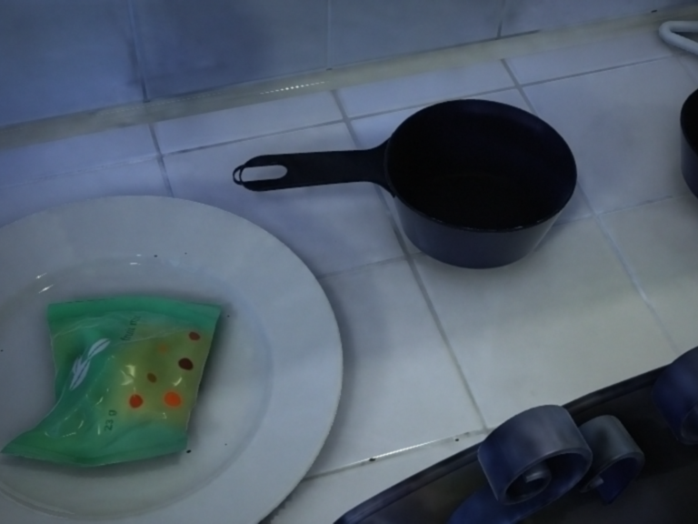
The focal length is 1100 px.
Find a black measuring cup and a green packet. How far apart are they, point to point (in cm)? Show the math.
Black measuring cup: at (494, 172), depth ≈ 62.9 cm
Green packet: at (97, 355), depth ≈ 50.0 cm
Gap across the image ≈ 21.2 cm
Depth gap = 62.9 - 50.0 = 12.9 cm
Straight-line distance = sqrt(gap across the image^2 + depth gap^2) = sqrt(21.2^2 + 12.9^2) = 24.8 cm
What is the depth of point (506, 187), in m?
0.627
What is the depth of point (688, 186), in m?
0.631
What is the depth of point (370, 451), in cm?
51.7
